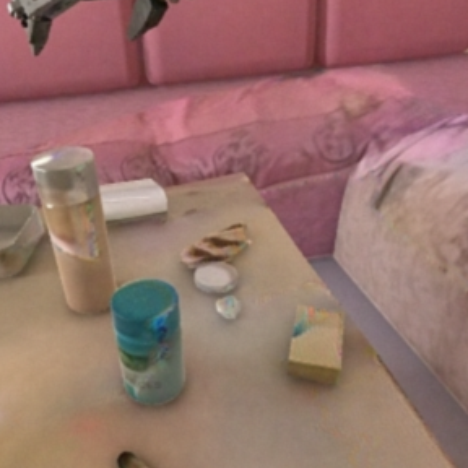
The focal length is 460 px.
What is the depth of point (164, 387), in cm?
44.5
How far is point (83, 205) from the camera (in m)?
0.492
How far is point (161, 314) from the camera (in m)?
0.395
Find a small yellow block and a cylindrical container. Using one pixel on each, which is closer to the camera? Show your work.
Small yellow block: at (314, 350), depth ≈ 47.2 cm
Cylindrical container: at (90, 265), depth ≈ 53.6 cm
Comparison: 47.2 < 53.6
Answer: small yellow block
